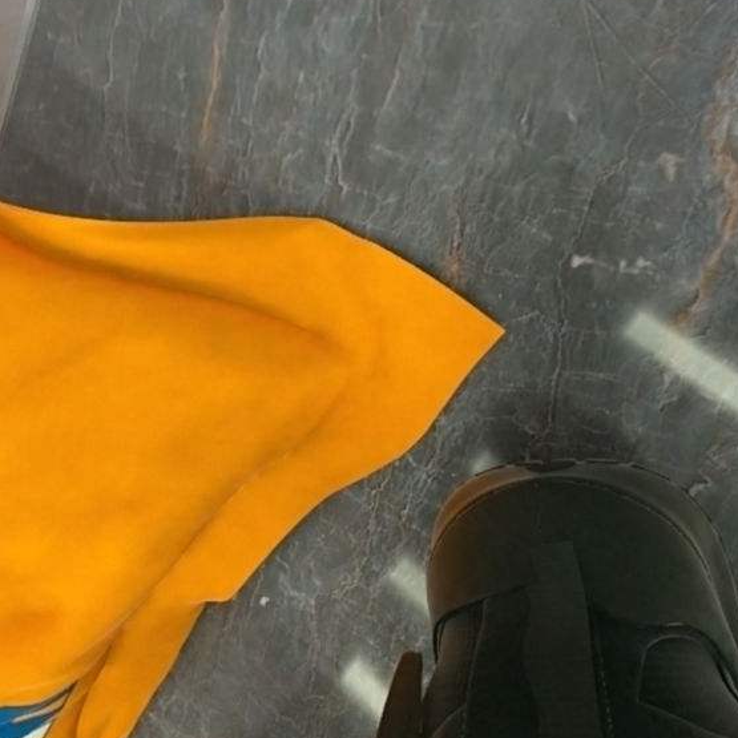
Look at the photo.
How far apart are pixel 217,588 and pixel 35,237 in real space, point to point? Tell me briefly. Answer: I get 19.7 cm.
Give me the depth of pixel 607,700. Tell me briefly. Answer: That's 6.4 cm.
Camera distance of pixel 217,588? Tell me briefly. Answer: About 25.2 cm.
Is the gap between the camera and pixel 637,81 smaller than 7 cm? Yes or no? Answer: No
